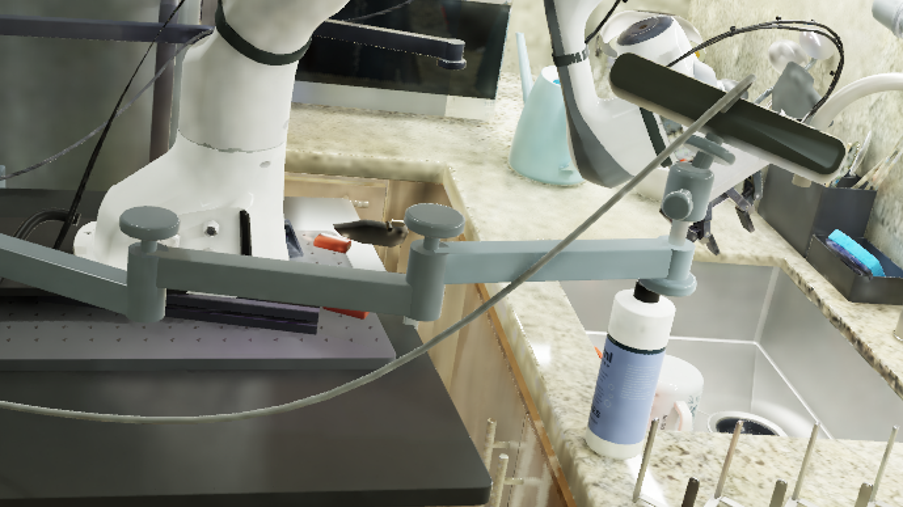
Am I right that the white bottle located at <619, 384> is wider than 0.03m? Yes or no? yes
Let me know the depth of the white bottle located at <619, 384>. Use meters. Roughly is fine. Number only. 1.3
